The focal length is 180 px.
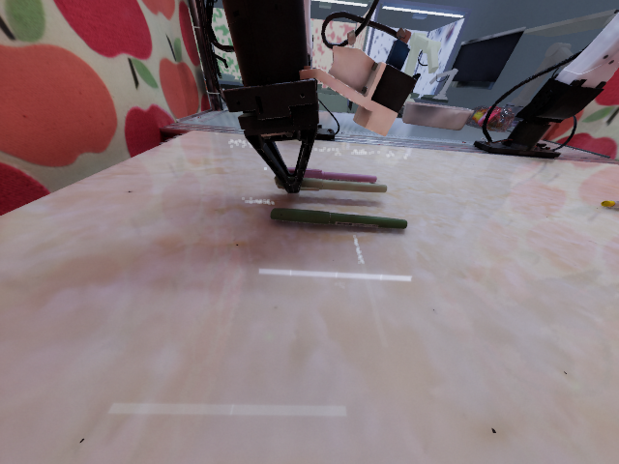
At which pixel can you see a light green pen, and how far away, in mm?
[352, 188], 222 mm

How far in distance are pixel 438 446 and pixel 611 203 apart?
0.450 metres

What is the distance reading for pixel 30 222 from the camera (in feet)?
0.525

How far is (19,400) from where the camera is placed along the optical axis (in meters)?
0.078

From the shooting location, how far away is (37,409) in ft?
0.252

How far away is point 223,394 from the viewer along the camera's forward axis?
0.084m

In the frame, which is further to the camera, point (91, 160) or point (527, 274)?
point (91, 160)

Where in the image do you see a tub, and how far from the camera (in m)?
(441,117), 0.696 m

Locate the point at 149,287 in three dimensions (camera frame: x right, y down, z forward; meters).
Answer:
(-0.106, 0.037, 0.122)

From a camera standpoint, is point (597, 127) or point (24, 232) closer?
point (24, 232)

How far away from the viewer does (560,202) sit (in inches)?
10.88

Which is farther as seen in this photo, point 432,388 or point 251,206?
point 251,206

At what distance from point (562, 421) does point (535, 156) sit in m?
0.700

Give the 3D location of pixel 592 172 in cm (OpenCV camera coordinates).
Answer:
(63.7, -13.4, 41.5)

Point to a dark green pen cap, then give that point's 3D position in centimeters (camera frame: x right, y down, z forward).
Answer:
[307,215], at (-0.2, -1.6, 17.9)

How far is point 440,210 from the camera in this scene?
9.10 inches

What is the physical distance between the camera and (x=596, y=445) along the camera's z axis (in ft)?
0.265

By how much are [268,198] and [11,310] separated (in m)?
0.188

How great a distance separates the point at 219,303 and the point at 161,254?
0.228ft

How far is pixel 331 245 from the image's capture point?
167 mm
